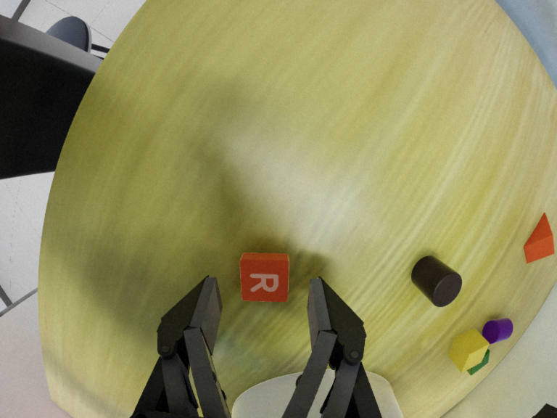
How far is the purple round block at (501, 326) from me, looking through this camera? roughly 15.5 cm
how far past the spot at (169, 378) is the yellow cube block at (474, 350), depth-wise roughly 7.5 cm
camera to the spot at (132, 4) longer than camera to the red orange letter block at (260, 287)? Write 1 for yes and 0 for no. 1
